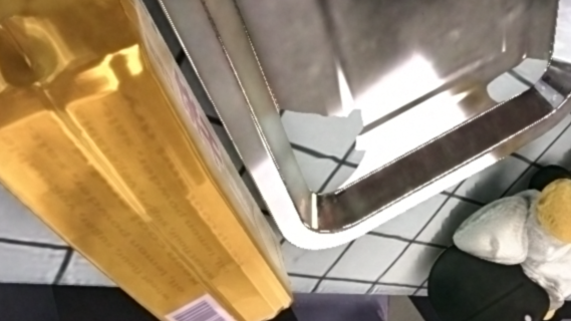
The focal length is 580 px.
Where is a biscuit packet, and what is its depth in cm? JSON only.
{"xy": [105, 113], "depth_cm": 14.9}
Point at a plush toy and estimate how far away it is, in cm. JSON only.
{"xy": [531, 267], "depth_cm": 33.9}
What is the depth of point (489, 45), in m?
0.263
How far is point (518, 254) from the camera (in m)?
0.326
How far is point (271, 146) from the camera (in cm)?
22.4
